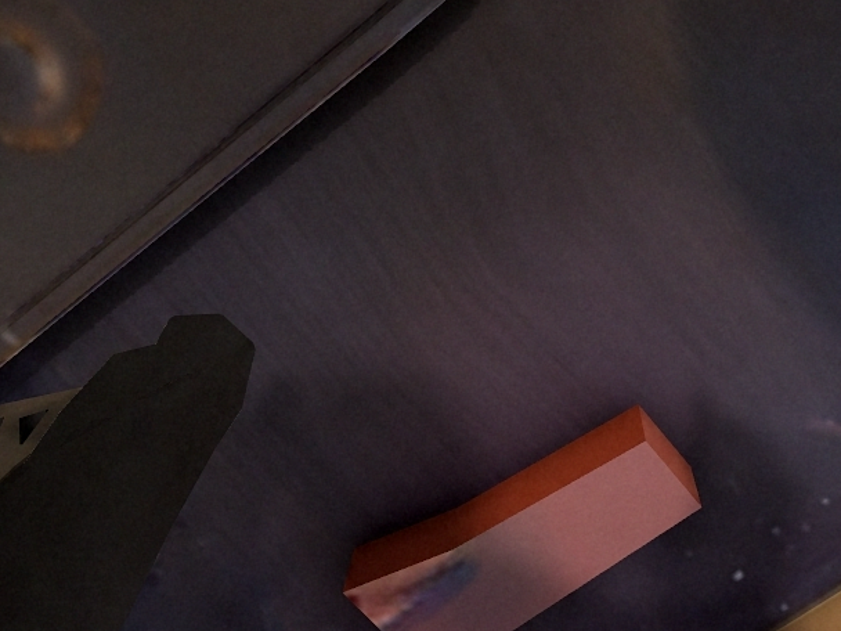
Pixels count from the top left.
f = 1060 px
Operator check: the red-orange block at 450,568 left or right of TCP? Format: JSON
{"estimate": "left"}
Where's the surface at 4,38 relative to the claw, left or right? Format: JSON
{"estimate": "left"}
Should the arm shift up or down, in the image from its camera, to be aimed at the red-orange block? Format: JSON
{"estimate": "down"}
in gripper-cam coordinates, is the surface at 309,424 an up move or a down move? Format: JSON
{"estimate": "down"}
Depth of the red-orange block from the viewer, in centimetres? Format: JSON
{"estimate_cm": 20.9}
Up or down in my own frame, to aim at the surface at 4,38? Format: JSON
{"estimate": "up"}
